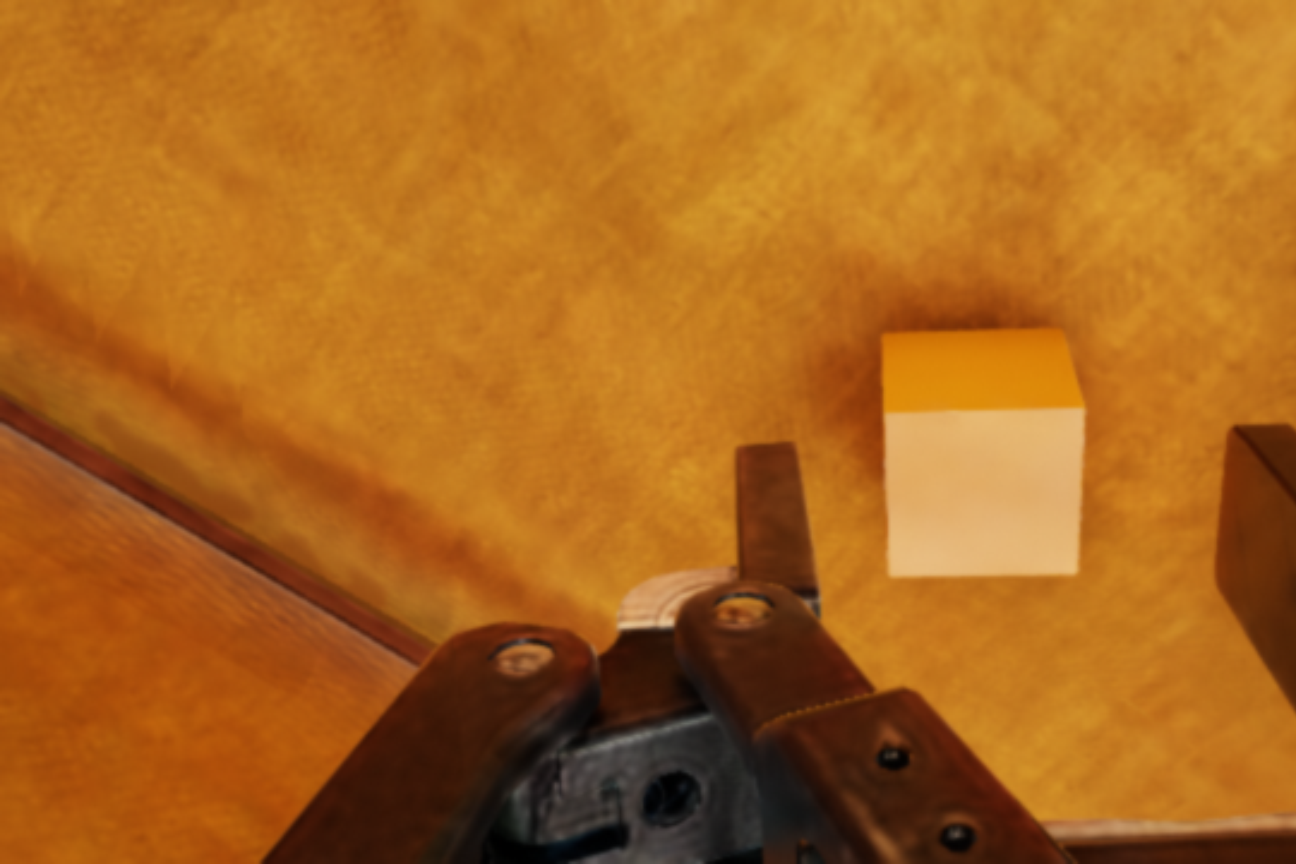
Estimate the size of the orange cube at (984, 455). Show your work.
Real size ~ 3.4 cm
Endpoints: (982, 331), (986, 575)
Size in pixels = sqrt((986 - 982)**2 + (575 - 331)**2) = 244 px
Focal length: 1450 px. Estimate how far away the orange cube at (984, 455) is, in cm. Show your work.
Depth = focal length * real size / size in pixels = 1450 * 3.4 / 244 = 20.2 cm
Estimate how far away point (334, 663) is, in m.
0.199
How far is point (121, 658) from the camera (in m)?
0.176
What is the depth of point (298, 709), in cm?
18.7
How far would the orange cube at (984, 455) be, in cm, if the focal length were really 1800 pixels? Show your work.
Depth = focal length * real size / size in pixels = 1800 * 3.4 / 244 = 25.1 cm
